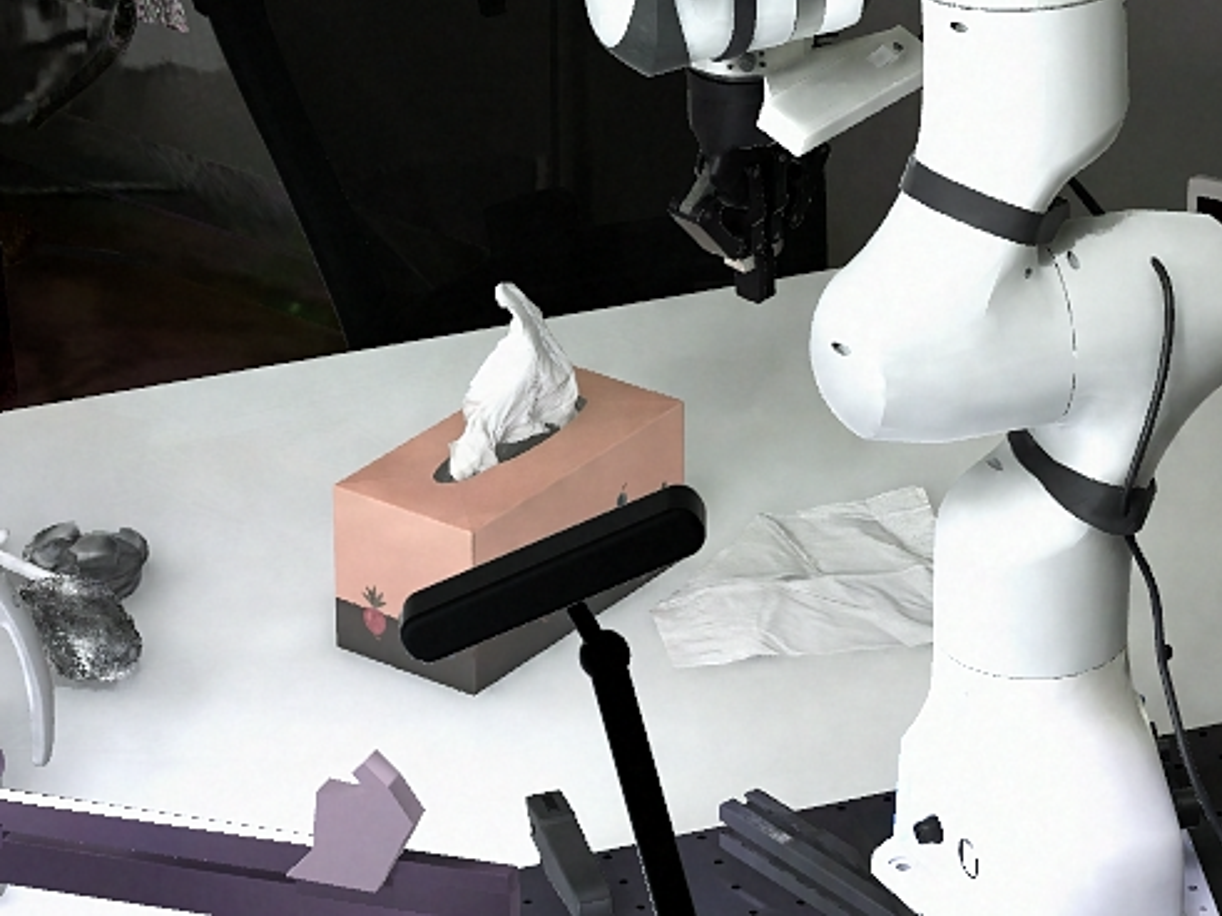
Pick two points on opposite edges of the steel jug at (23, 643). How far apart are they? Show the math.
Physical size ≈ 11.7 cm
Edges: (8, 577), (51, 756)
Size in pixels = √((51 - 8)² + (756 - 577)²) = 184 px
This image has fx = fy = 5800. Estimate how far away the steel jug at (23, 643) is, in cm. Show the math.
Depth = focal length · physical size / size in pixels = 5800 · 11.7 / 184 = 368.8 cm
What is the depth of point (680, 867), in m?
3.021
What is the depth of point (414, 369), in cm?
421.3
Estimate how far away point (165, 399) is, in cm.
416.4
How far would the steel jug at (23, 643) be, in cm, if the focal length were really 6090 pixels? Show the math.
Depth = focal length · physical size / size in pixels = 6090 · 11.7 / 184 = 387.2 cm
